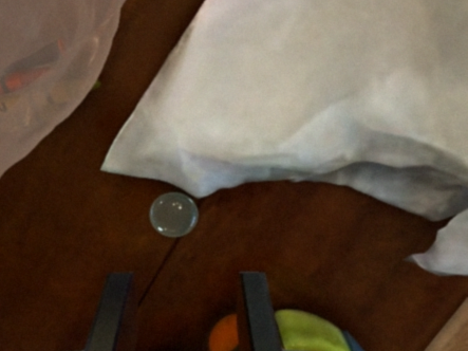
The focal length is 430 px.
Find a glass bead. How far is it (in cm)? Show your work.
Position in the image: (185, 214)
Opposite edges: (150, 214), (198, 214)
Span in the image = 198 - 150 = 48 px
True span ≈ 2.0 cm
Depth = focal length × true span / span in the image = 430 × 2.0 / 48 = 17.9 cm
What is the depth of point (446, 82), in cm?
13.0
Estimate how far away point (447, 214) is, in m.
0.170
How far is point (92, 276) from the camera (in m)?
0.192
